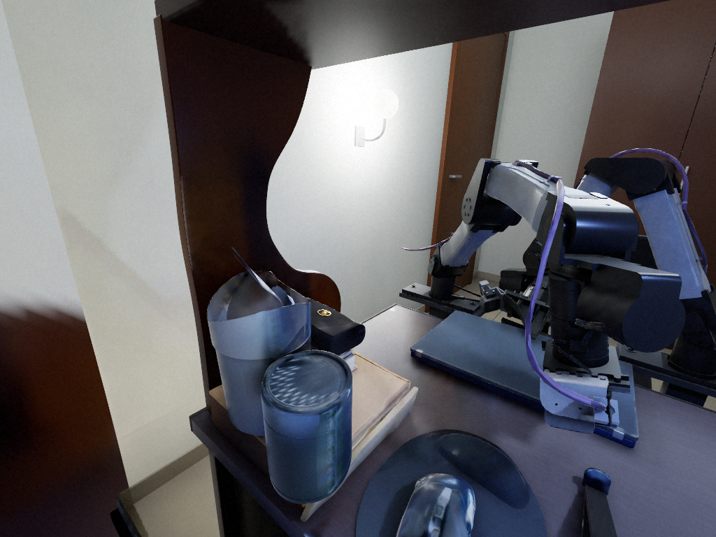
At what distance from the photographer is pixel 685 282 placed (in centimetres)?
57.8

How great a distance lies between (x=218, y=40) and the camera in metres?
0.38

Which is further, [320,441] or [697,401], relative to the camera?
[697,401]

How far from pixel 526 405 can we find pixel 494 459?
159 millimetres

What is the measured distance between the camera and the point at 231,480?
0.52m

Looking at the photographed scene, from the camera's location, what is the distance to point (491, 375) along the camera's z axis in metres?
0.56

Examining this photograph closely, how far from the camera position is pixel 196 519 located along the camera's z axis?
3.476ft

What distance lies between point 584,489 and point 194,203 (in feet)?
1.86

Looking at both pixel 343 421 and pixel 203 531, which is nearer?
pixel 343 421

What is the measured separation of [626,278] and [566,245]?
7.1cm

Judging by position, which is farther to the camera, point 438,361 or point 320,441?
point 438,361

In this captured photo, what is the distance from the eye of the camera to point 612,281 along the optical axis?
312 mm

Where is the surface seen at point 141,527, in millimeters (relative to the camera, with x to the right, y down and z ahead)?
(-675, 808, 1030)

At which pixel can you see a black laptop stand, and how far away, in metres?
(598, 488), 0.379 metres

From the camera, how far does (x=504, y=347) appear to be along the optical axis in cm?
65.5

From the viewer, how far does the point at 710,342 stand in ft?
1.83

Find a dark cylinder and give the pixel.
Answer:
(296, 411)

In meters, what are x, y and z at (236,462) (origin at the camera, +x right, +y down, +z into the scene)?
(-0.150, 0.240, 0.409)

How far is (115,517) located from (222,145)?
1301 millimetres
